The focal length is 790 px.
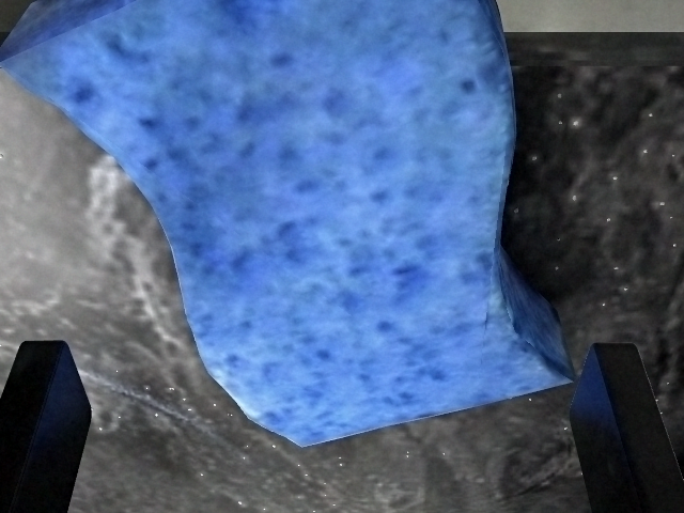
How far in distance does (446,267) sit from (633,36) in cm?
5.9

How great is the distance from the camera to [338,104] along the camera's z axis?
0.13 metres

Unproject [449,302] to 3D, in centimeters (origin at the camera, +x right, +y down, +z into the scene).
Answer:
(2.2, 0.9, 16.0)

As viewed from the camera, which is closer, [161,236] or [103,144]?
[103,144]

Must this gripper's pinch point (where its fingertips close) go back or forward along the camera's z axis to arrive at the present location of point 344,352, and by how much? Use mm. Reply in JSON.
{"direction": "forward", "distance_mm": 25}

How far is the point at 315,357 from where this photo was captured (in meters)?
0.17

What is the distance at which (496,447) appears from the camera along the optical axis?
0.783ft

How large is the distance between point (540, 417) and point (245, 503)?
0.335 ft

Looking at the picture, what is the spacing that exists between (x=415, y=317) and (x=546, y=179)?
0.136 ft

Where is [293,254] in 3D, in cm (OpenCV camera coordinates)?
(-0.9, 0.0, 15.1)

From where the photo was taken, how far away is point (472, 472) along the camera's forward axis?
0.25 metres

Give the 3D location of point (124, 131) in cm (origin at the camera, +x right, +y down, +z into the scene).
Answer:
(-3.6, -2.1, 13.3)

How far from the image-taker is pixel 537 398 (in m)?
0.22

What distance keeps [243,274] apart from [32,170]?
5.3 cm

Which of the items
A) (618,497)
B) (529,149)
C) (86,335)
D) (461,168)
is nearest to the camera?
(618,497)

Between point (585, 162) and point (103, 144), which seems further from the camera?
point (585, 162)

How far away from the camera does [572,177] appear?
0.555 feet

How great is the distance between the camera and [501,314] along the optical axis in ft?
0.53

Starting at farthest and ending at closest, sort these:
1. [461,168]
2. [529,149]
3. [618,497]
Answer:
[529,149], [461,168], [618,497]

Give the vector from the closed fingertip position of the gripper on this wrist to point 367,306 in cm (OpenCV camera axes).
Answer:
(0.7, -0.2, 1.5)

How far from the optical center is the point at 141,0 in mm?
118

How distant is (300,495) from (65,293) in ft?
0.36

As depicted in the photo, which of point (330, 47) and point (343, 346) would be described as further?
point (343, 346)

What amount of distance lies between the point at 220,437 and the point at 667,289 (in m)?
0.13

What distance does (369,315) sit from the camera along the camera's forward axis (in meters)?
0.16

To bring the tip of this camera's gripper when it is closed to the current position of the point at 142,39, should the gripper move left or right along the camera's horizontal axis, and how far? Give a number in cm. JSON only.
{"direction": "left", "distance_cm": 2.8}

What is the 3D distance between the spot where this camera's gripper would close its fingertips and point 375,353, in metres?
0.03
